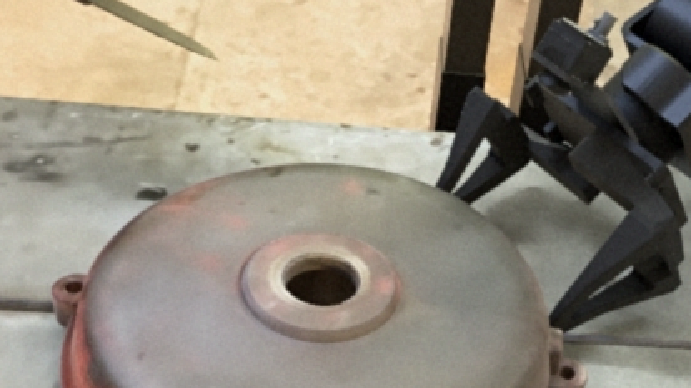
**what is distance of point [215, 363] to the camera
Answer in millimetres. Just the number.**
488

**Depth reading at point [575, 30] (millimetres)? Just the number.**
522

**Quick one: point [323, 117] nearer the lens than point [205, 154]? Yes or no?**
No

